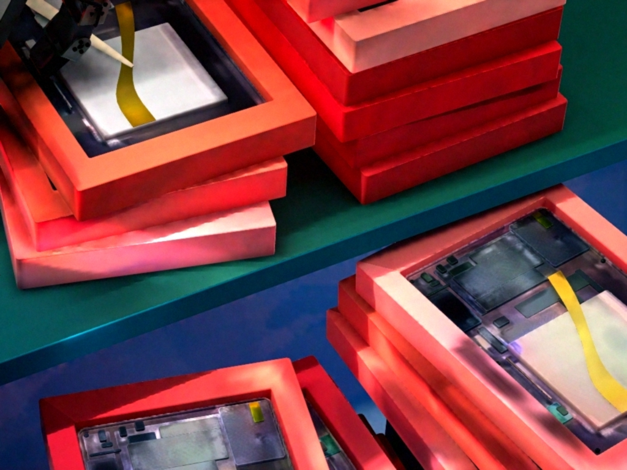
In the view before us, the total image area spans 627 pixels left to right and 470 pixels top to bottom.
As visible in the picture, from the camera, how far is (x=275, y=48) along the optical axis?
5.739 ft

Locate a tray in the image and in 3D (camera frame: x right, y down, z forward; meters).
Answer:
(130, 182), at (-0.148, -0.043, 1.590)

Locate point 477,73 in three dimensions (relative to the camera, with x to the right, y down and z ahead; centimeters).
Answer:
(14.1, -13.9, 170.2)

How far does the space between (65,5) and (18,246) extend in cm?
20.5

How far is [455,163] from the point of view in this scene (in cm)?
175.9

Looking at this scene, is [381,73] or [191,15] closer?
[381,73]

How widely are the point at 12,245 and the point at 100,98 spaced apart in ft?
0.48

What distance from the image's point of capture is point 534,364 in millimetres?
1670

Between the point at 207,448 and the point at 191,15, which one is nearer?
the point at 207,448

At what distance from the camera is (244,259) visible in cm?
167.2

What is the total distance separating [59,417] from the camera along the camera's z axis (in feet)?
5.40

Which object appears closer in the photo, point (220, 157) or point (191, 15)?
point (220, 157)

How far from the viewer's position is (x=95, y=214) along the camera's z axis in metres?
1.59

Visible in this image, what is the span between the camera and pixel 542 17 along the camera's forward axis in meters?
1.71

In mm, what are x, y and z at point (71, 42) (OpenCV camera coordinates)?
(-202, -161, 1649)

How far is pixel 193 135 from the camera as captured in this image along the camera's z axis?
1.62 metres

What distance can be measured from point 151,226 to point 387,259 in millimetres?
231

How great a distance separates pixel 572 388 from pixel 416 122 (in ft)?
0.87
